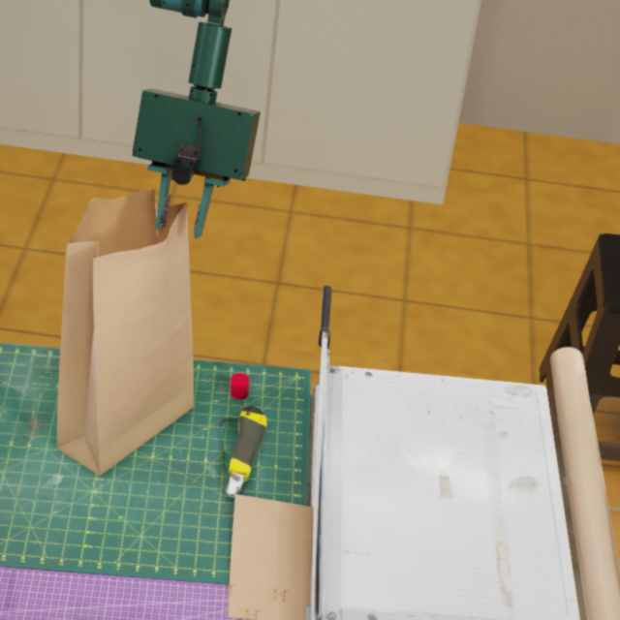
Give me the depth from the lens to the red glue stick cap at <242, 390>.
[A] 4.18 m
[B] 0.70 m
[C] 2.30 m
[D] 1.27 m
C

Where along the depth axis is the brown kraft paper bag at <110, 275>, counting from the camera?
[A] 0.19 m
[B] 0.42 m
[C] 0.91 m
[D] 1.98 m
D

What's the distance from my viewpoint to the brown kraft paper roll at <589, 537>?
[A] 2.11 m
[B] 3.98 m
A

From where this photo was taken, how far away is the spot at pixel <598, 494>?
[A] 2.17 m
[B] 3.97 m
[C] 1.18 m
A

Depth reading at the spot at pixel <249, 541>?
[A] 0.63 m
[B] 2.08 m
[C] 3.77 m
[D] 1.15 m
B

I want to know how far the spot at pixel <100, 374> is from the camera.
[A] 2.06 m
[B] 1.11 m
A

